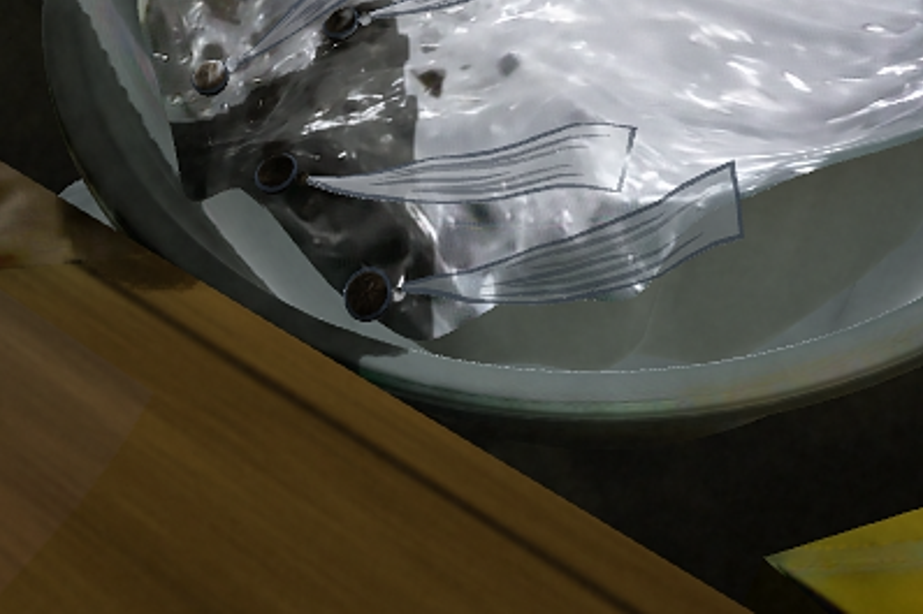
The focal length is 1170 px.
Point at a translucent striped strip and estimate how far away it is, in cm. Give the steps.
Pixel: (601, 260)
Edge pixels: (355, 319), (741, 206)
Apparent size = √((741 − 355)² + (319 − 206)²) = 402 px
True size ≈ 17.8 cm
Depth = focal length × true size ÷ apparent size = 1170 × 17.8 ÷ 402 = 51.8 cm
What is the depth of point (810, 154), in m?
0.514
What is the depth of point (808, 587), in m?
0.444
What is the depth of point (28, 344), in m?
0.416
